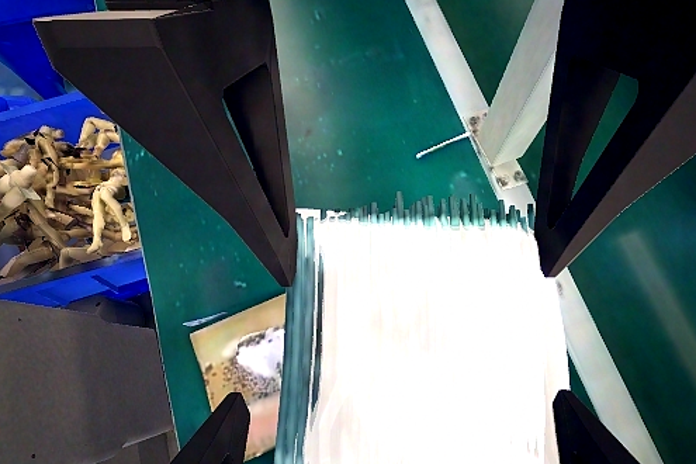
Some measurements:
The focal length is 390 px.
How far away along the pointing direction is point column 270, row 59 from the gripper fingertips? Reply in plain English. Close to 5.8 centimeters.
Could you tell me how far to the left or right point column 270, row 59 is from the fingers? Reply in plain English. For point column 270, row 59: 3.6 centimeters to the left.
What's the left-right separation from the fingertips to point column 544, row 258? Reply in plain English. That's 4.6 centimeters to the right.
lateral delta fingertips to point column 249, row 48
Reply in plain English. 3.6 centimeters to the left, more or less.
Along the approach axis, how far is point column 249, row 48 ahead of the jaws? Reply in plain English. Close to 4.2 centimeters.
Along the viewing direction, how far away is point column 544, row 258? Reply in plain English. Depth: 12.1 centimeters.
